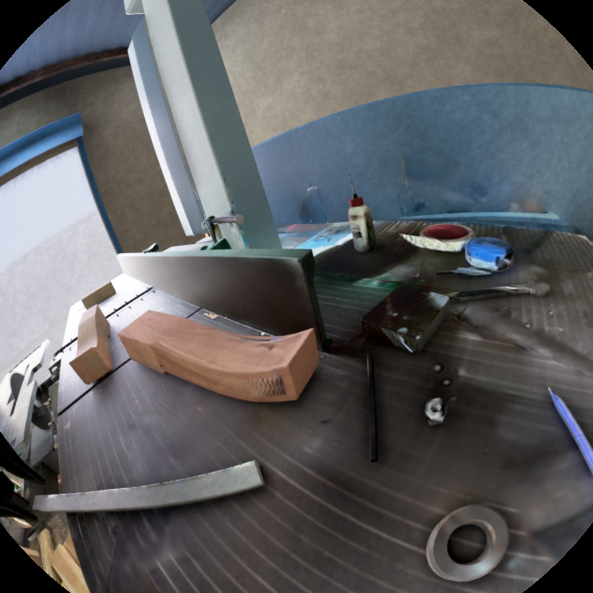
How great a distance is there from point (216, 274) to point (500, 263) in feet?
1.186

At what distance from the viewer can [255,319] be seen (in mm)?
299

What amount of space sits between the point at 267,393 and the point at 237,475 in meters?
0.069

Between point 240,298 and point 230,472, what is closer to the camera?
point 230,472

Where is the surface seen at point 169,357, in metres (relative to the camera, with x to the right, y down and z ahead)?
(-0.126, 0.060, 0.229)

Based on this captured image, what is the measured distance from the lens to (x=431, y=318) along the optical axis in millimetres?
206

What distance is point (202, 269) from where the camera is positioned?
0.330 m

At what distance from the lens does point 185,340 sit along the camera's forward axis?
0.793ft

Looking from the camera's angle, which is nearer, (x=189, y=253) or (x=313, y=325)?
(x=313, y=325)

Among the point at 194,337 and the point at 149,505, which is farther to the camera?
the point at 194,337

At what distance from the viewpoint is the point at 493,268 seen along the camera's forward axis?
10.15 inches

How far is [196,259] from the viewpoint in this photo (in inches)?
12.96

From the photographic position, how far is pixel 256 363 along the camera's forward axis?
0.629ft

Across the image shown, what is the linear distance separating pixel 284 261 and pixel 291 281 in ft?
0.060

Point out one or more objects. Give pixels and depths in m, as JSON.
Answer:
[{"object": "white bottle", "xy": [362, 233], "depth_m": 0.407}, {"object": "reddish orange wood block", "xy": [281, 366], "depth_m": 0.172}, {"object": "blue pencil", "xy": [563, 406], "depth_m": 0.093}, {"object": "long grey metal bar", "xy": [192, 485], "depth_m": 0.135}, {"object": "grey spacer ring", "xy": [480, 519], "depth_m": 0.069}]

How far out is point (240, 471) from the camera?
5.61 inches

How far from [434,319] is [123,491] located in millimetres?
303

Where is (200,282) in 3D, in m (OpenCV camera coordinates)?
(-0.140, -0.021, 0.358)
